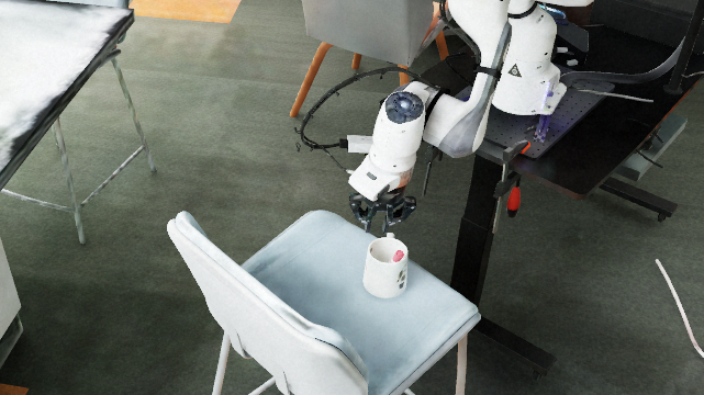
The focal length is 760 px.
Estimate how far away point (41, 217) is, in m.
2.839
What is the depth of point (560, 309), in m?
2.470
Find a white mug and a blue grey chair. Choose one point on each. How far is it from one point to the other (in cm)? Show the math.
White mug: pixel (380, 271), depth ≈ 164.3 cm
Blue grey chair: pixel (278, 314), depth ≈ 126.7 cm
Offset across the image ≈ 22.1 cm
Depth offset = 164.3 − 126.7 = 37.6 cm
Total distance = √(offset across the image² + depth offset²) = √(22.1² + 37.6²) = 43.6 cm
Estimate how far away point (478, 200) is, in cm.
204.4
